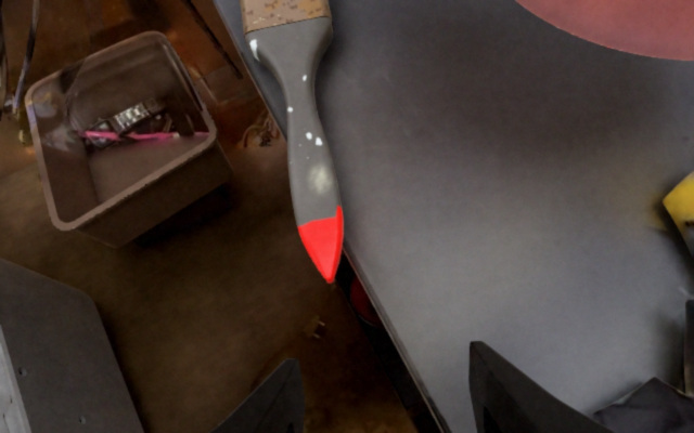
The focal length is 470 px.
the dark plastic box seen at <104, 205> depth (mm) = 513
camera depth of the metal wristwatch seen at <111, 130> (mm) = 654
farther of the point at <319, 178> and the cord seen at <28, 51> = cord seen at <28, 51>
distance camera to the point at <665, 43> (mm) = 106
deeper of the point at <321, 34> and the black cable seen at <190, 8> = black cable seen at <190, 8>
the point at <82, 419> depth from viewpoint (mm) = 459
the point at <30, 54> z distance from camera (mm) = 465
